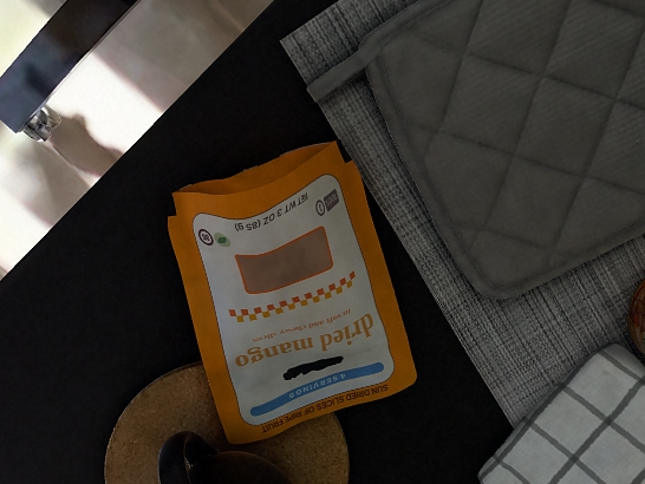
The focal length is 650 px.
What's the dried mango package's width, in centimetres? Roughly is fine. Return JSON.
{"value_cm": 14}

how far away is the white checkered cloth from the camera in this shot
Answer in centimetres. Roughly is fine. Return JSON.
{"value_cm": 46}

